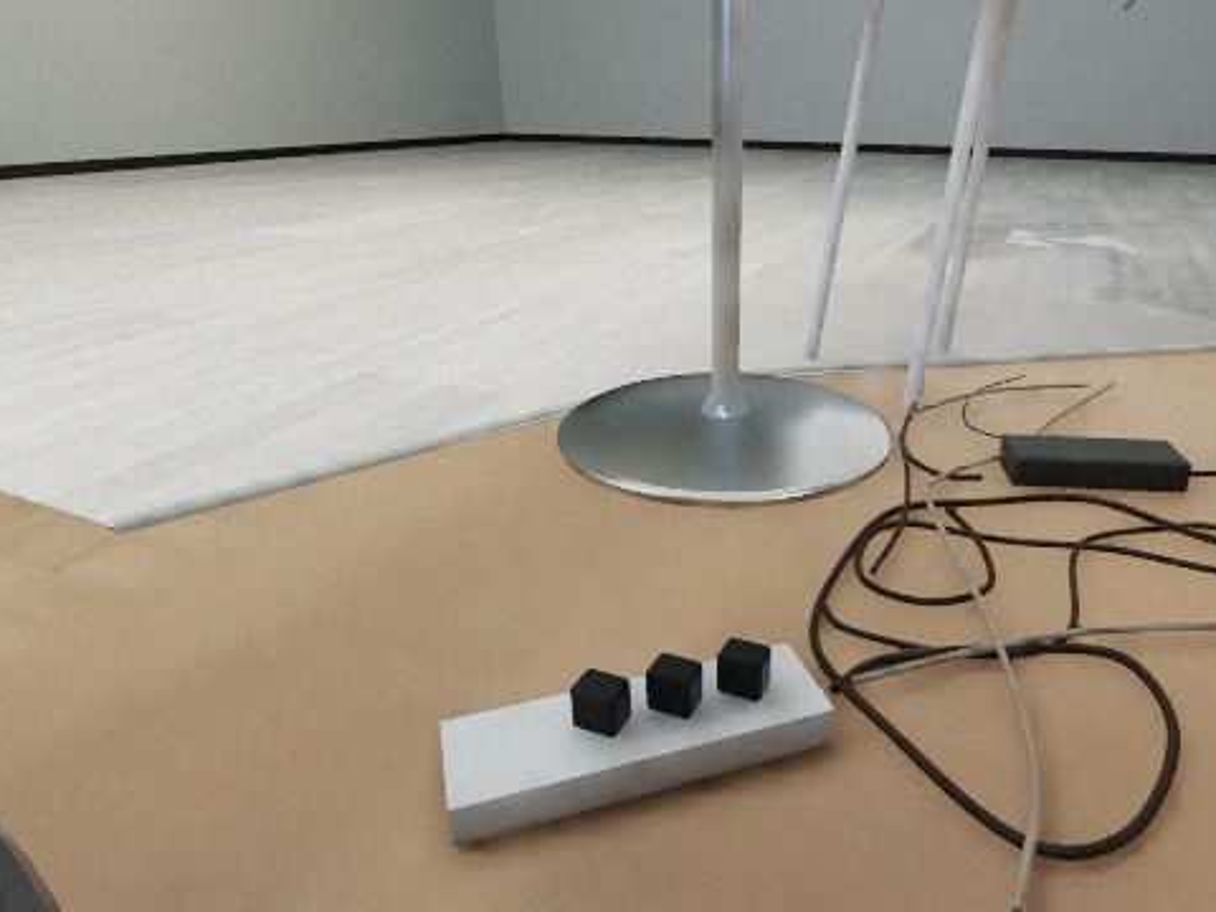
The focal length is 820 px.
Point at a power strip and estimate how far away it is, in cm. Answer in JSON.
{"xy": [644, 720], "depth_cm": 49.7}
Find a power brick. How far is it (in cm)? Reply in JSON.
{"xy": [1065, 469], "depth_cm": 85.1}
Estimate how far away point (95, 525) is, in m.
0.775
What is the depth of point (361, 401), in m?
1.079
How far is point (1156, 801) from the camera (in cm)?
47.0
